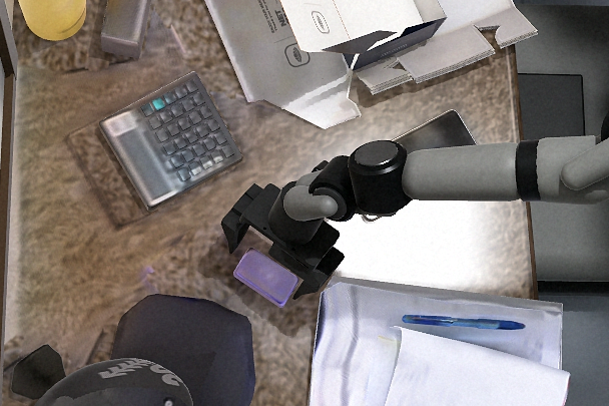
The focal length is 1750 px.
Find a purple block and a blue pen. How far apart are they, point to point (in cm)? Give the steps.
Purple block: pixel (262, 277), depth ≈ 205.8 cm
Blue pen: pixel (494, 324), depth ≈ 206.1 cm
Offset in the image plane ≈ 27.9 cm
Depth offset = 206.1 − 205.8 = 0.3 cm
Total distance = √(offset in the image plane² + depth offset²) = √(27.9² + 0.3²) = 27.9 cm
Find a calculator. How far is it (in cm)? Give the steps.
Location: (185, 150)
Edge pixels: (122, 168), (219, 114)
Size in pixels = √((219 − 122)² + (168 − 114)²) = 111 px
Real size ≈ 13.7 cm
Distance from the camera = focal length × real size ÷ size in pixels = 1750 × 13.7 ÷ 111 = 216.0 cm
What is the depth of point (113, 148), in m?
2.093
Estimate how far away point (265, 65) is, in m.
2.148
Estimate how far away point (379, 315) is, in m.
2.059
